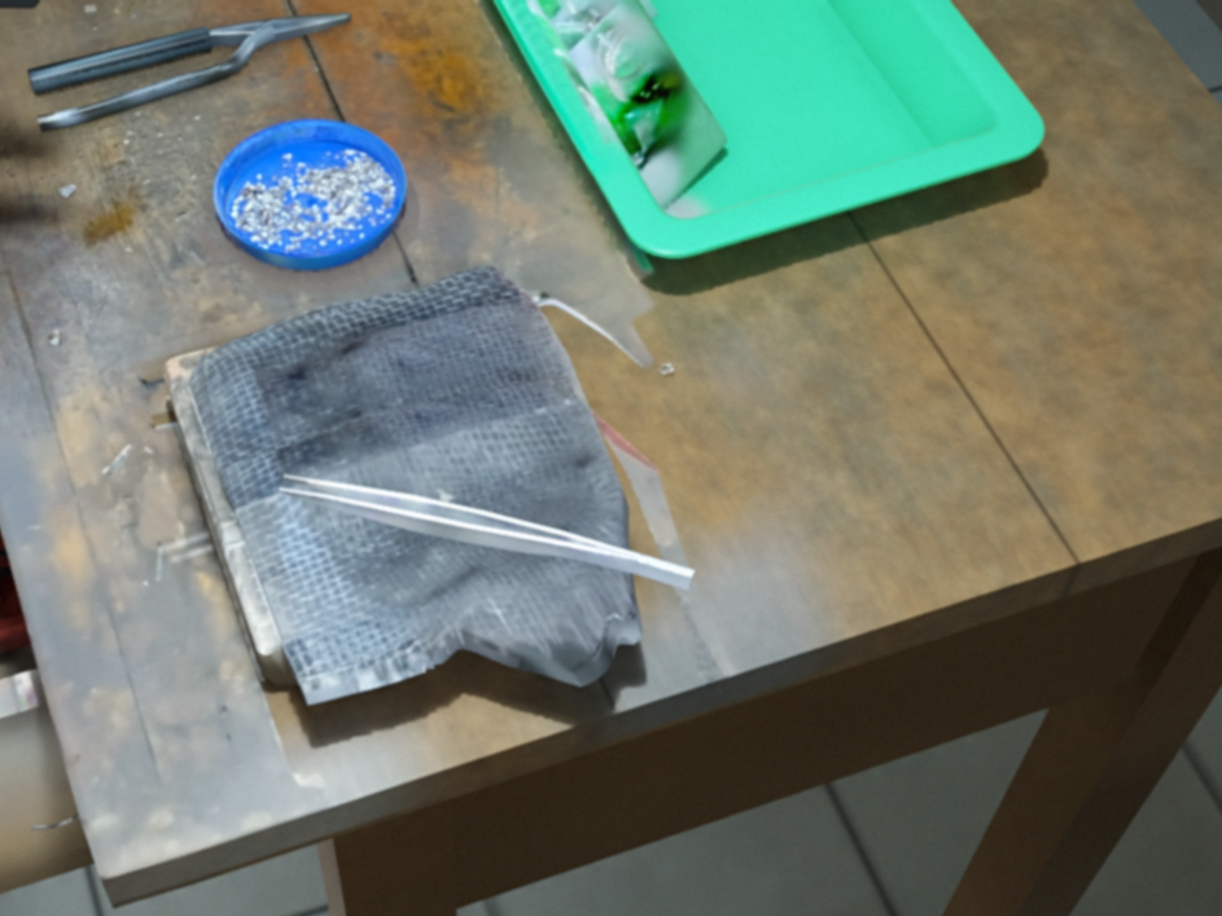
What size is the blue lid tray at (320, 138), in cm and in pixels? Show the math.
Actual size ≈ 8.3 cm
Edge pixels: (212, 195), (404, 195)
Size in pixels = 404 − 212 = 192 px
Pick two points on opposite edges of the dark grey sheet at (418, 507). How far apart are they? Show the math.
Actual size ≈ 13.8 cm
Edge pixels: (255, 570), (602, 438)
Size in pixels = √((602 − 255)² + (570 − 438)²) = 371 px
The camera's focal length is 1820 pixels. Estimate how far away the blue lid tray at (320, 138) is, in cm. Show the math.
Depth = focal length × actual size / size in pixels = 1820 × 8.3 / 192 = 78.7 cm
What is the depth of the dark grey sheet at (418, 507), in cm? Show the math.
Depth = focal length × actual size / size in pixels = 1820 × 13.8 / 371 = 67.7 cm
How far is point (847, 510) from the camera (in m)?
0.709
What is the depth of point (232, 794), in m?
0.645
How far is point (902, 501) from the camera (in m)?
0.710
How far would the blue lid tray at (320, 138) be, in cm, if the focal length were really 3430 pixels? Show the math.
Depth = focal length × actual size / size in pixels = 3430 × 8.3 / 192 = 148.3 cm
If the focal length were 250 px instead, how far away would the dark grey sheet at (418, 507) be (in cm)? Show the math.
Depth = focal length × actual size / size in pixels = 250 × 13.8 / 371 = 9.3 cm
